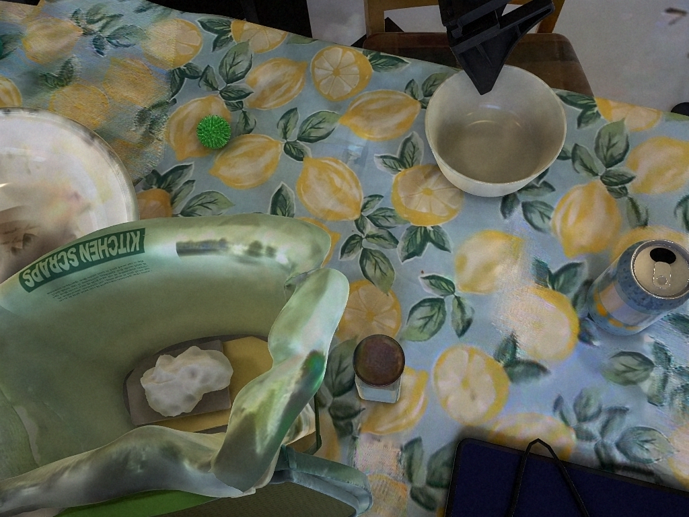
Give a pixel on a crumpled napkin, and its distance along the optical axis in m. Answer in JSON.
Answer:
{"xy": [169, 392], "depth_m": 0.599}

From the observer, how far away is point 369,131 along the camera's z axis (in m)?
0.763

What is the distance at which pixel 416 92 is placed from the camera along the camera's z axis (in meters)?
0.777

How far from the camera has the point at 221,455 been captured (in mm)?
397

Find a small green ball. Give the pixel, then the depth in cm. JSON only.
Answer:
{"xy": [210, 133], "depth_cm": 74.1}

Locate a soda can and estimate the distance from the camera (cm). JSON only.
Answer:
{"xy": [626, 307], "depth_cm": 58.7}

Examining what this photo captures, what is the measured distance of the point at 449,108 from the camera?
0.733 m

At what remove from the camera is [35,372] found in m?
0.547

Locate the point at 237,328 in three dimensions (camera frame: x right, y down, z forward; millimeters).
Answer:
(-109, 72, 667)

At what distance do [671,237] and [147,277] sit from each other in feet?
1.748

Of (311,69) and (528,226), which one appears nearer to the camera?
(528,226)

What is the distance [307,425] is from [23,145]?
1.529 ft

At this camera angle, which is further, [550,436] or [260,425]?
[550,436]

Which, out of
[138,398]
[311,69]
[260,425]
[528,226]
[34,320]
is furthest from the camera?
[311,69]

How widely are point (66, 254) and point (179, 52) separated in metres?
0.405

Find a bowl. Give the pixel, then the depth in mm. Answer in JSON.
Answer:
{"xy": [487, 162], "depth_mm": 733}

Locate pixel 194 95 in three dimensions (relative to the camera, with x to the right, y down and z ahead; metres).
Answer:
(-0.183, -0.198, 0.796)

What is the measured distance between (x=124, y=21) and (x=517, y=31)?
0.503 m

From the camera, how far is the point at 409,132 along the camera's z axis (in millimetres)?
759

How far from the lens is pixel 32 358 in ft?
1.793

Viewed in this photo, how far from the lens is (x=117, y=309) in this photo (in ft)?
1.890
